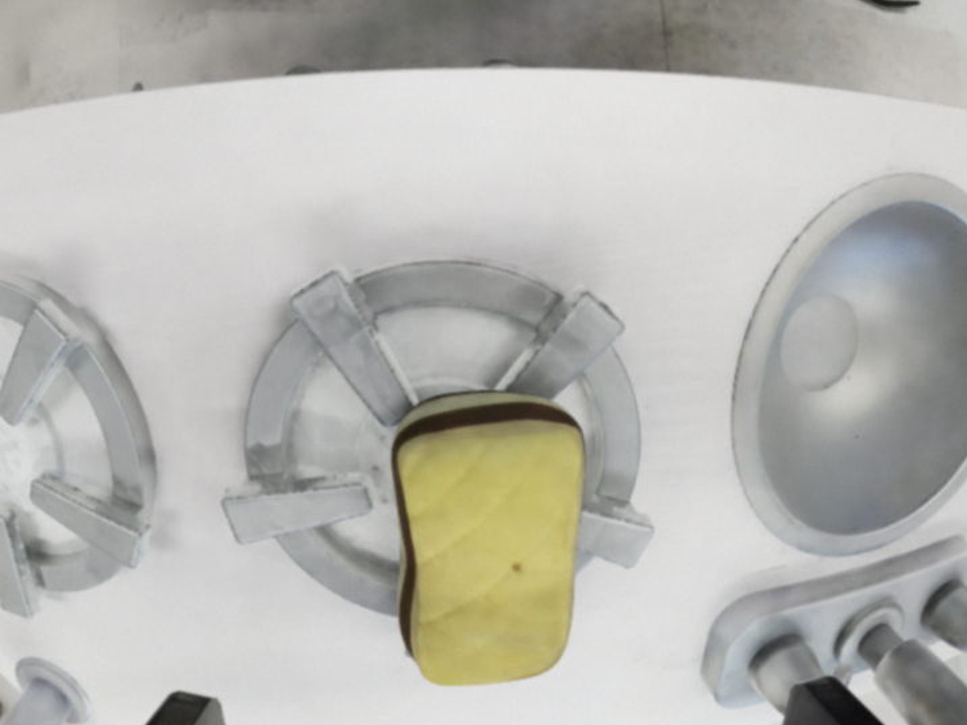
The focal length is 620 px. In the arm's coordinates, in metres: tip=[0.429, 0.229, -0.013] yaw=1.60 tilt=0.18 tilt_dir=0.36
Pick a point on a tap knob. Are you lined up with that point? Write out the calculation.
Tap knob: at (951, 604)
Spot straight below the gripper: (480, 547)
Offset right in the picture ≈ 0.222 m
Offset up in the picture ≈ -0.095 m
Picture right, in the arm's axes = (cos(yaw), sin(yaw)) = (cos(1.60), sin(1.60)) = (-0.029, 1.000)
Picture up, in the arm's axes = (-sin(yaw), cos(yaw)) = (-1.000, -0.029)
Move = offset right × picture right + offset up × picture up = 0.222 × (-0.029, 1.000) + (-0.095) × (-1.000, -0.029) = (0.089, 0.225) m
Goal = tip + move = (0.429, 0.229) + (0.089, 0.225) = (0.518, 0.454) m
Distance to move = √(0.089² + 0.225²) = 0.242 m
Lined up (within 0.02 m)? 0.242 ≥ 0.02, so no
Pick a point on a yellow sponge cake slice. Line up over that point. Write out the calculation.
Yellow sponge cake slice: at (509, 546)
Spot straight below the gripper: (480, 547)
Offset right in the picture ≈ 0.007 m
Offset up in the picture ≈ 0.001 m
Picture right, in the arm's axes = (cos(yaw), sin(yaw)) = (cos(1.60), sin(1.60)) = (-0.029, 1.000)
Picture up, in the arm's axes = (-sin(yaw), cos(yaw)) = (-1.000, -0.029)
Move = offset right × picture right + offset up × picture up = 0.007 × (-0.029, 1.000) + 0.001 × (-1.000, -0.029) = (-0.001, 0.007) m
Goal = tip + move = (0.429, 0.229) + (-0.001, 0.007) = (0.428, 0.236) m
Distance to move = √((-0.001)² + 0.007²) = 0.007 m
Lined up before moving (within 0.02 m)? 0.007 < 0.02, so yes
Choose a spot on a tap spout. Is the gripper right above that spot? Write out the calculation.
Tap spout: at (933, 709)
Spot straight below the gripper: (480, 547)
Offset right in the picture ≈ 0.116 m
Offset up in the picture ≈ -0.043 m
Picture right, in the arm's axes = (cos(yaw), sin(yaw)) = (cos(1.60), sin(1.60)) = (-0.029, 1.000)
Picture up, in the arm's axes = (-sin(yaw), cos(yaw)) = (-1.000, -0.029)
Move = offset right × picture right + offset up × picture up = 0.116 × (-0.029, 1.000) + (-0.043) × (-1.000, -0.029) = (0.040, 0.117) m
Goal = tip + move = (0.429, 0.229) + (0.040, 0.117) = (0.469, 0.346) m
Distance to move = √(0.040² + 0.117²) = 0.124 m
Lined up (within 0.02 m)? 0.124 ≥ 0.02, so no
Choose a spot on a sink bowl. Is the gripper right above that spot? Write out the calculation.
Sink bowl: at (829, 463)
Spot straight below the gripper: (480, 547)
Offset right in the picture ≈ 0.177 m
Offset up in the picture ≈ -0.041 m (measured parallel to the ground, though from here the point appears above the landing spot)
Picture right, in the arm's axes = (cos(yaw), sin(yaw)) = (cos(1.60), sin(1.60)) = (-0.029, 1.000)
Picture up, in the arm's axes = (-sin(yaw), cos(yaw)) = (-1.000, -0.029)
Move = offset right × picture right + offset up × picture up = 0.177 × (-0.029, 1.000) + (-0.041) × (-1.000, -0.029) = (0.036, 0.178) m
Goal = tip + move = (0.429, 0.229) + (0.036, 0.178) = (0.465, 0.407) m
Distance to move = √(0.036² + 0.178²) = 0.182 m
Lined up (within 0.02 m)? 0.182 ≥ 0.02, so no
